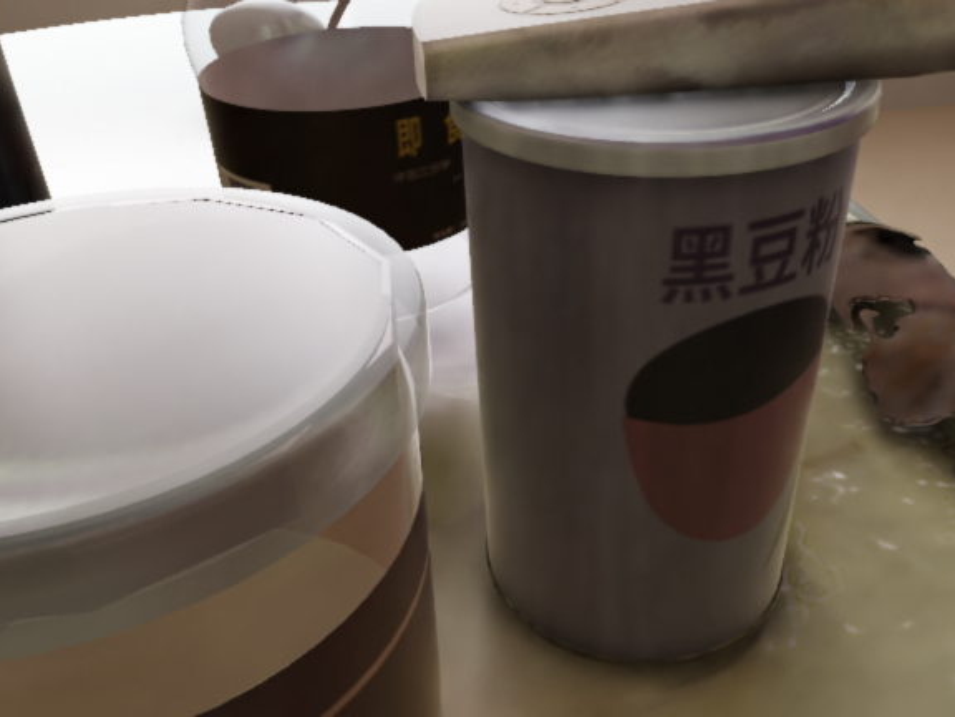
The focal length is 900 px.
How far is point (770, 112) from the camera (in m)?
0.198
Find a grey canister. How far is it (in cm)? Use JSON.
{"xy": [692, 389], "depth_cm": 21.6}
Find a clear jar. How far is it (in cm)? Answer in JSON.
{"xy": [75, 447], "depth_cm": 10.9}
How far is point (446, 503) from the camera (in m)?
0.338
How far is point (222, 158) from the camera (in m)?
0.422
